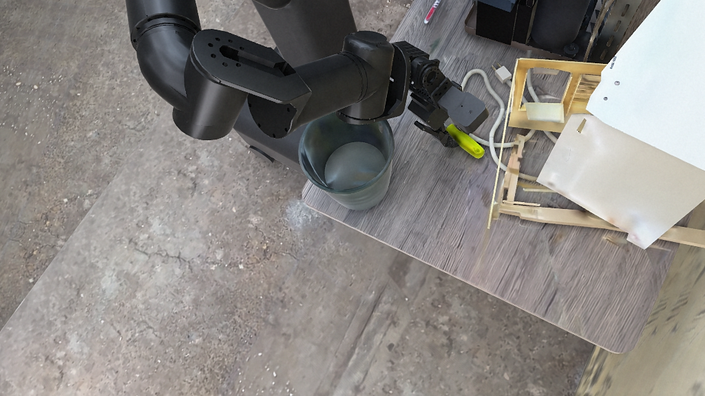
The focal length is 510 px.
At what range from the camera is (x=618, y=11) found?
0.870 metres

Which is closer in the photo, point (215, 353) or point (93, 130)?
point (215, 353)

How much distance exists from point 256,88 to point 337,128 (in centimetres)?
41.3

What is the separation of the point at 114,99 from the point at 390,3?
115.7 centimetres

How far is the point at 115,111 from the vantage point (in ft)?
6.707

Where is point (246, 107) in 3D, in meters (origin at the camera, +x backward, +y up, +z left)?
(-1.658, 0.292, 0.343)

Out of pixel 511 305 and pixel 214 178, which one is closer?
pixel 511 305

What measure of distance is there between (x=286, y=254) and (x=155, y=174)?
2.007ft

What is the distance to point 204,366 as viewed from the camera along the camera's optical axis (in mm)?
1679

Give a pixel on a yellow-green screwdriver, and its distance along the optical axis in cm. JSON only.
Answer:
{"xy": [472, 144], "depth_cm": 99.3}

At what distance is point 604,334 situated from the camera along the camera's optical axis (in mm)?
869

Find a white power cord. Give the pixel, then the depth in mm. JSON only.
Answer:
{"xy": [497, 123], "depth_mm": 1014}

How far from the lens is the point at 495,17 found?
100.8cm

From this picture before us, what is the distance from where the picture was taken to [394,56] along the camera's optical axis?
0.794m

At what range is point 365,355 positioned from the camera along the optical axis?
161.0 centimetres

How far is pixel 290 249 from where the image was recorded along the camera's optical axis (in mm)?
1754

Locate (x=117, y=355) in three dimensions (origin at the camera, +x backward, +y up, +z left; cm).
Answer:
(-173.7, -53.3, 79.4)

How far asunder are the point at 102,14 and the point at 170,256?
1.152m

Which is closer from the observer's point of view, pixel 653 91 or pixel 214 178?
pixel 653 91
